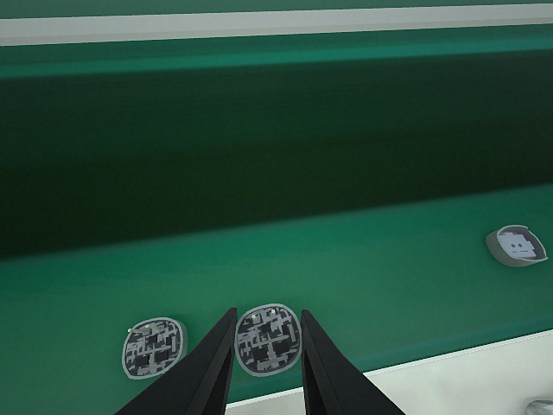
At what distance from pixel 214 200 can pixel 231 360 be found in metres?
0.11

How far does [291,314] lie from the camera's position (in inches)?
4.01

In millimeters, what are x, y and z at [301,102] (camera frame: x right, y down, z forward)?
(26, -107, 235)

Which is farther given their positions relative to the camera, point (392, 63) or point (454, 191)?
point (392, 63)

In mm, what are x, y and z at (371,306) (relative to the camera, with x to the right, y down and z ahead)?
(57, 59, 138)

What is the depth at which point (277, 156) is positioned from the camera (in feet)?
0.64

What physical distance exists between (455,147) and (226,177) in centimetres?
20.7

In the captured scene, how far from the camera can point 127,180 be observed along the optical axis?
0.18 m

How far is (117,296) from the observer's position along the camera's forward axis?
0.14 meters

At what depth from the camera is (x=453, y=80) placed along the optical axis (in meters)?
0.27

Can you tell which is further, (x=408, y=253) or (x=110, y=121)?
(x=110, y=121)

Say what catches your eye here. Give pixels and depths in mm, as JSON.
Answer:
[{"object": "grey housing", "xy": [257, 372], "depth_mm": 90}]

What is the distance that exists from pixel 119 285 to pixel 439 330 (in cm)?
19.0

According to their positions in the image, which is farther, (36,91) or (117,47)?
(117,47)

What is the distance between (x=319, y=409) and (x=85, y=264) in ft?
0.50

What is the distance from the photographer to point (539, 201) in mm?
182

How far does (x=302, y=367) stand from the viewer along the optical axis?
0.299ft

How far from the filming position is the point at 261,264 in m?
0.15
